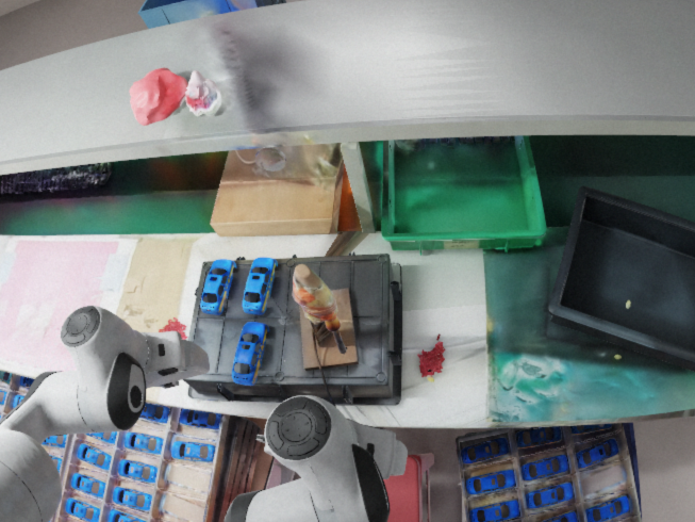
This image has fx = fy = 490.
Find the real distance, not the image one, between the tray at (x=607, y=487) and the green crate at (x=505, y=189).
83.9 centimetres

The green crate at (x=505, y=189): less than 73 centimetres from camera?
no

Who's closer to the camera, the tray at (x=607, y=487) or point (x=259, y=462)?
the tray at (x=607, y=487)

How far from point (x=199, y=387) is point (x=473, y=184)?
77.0 centimetres

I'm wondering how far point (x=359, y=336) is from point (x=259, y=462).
64.5 centimetres

